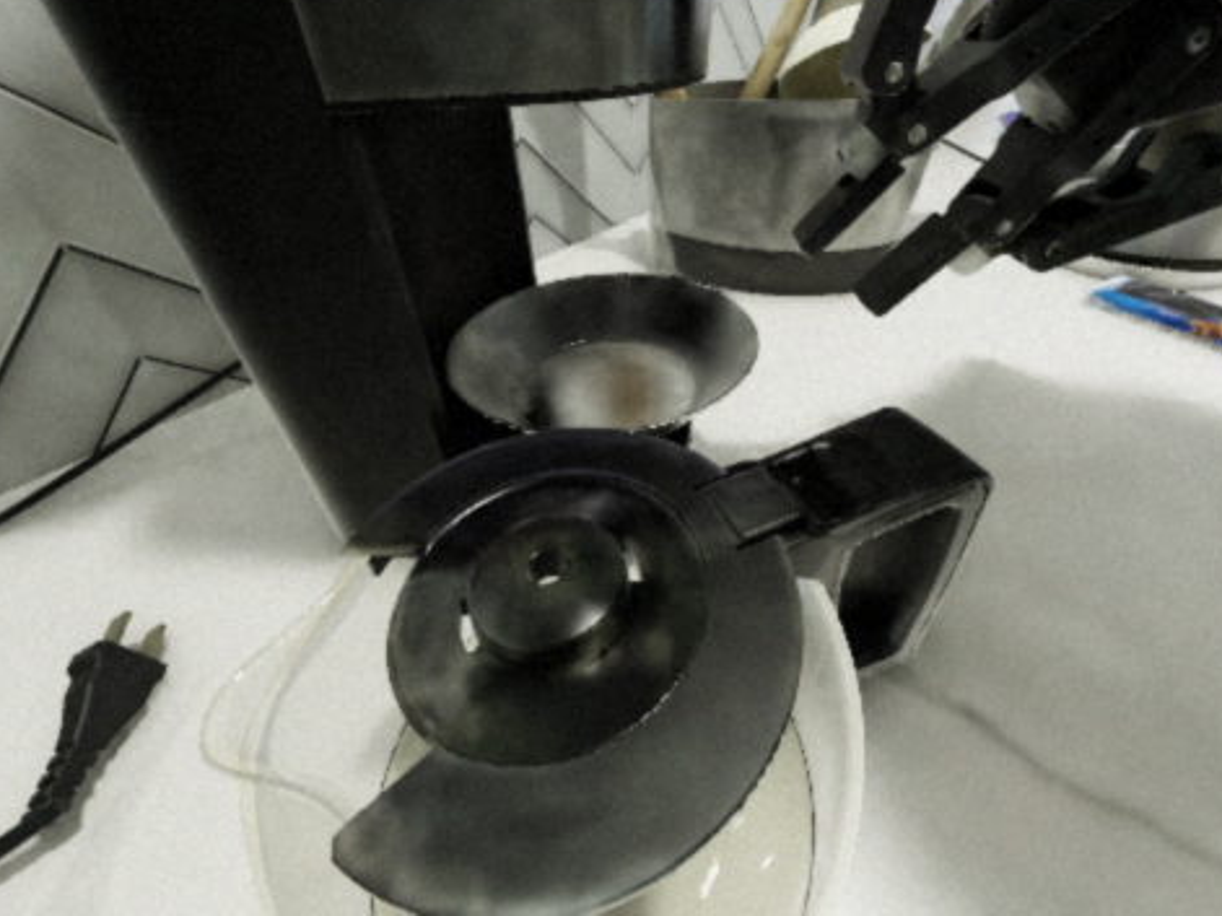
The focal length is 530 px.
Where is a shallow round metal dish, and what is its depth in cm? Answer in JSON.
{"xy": [621, 380], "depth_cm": 24.5}
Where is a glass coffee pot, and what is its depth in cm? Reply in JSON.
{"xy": [400, 740], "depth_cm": 16.3}
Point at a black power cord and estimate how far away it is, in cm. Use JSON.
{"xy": [92, 714], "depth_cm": 16.6}
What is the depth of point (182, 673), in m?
0.194
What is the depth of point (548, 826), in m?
0.071
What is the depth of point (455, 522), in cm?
11.6
